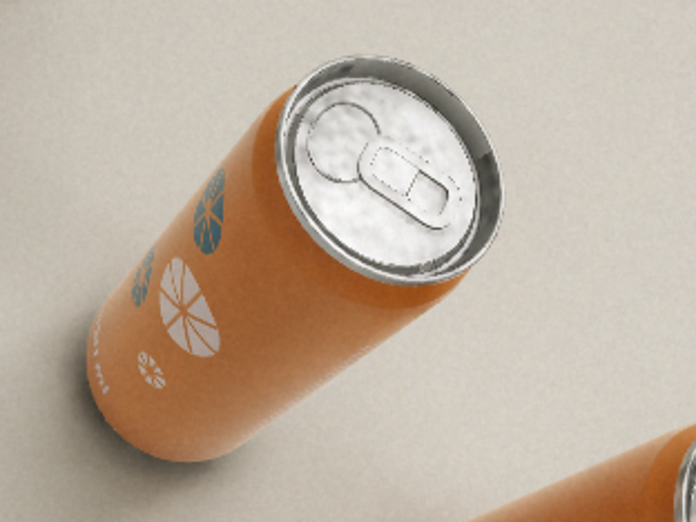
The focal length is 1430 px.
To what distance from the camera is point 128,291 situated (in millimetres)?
373

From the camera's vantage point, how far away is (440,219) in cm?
30.3

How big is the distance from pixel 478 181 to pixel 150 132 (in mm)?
161

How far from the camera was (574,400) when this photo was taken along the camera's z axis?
1.573 feet

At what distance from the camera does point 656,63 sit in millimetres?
556

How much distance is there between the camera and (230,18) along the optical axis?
47.7 centimetres

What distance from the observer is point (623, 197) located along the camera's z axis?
1.714ft

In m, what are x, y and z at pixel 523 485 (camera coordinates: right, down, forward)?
(0.054, 0.069, 0.459)

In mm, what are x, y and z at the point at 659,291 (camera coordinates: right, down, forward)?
(108, 10, 513)

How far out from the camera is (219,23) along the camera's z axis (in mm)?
475

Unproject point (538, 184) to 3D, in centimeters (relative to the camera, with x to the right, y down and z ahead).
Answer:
(6.7, -2.7, 50.8)

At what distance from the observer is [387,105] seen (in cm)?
31.1

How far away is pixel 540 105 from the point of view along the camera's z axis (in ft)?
1.714

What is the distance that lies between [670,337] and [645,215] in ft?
0.151
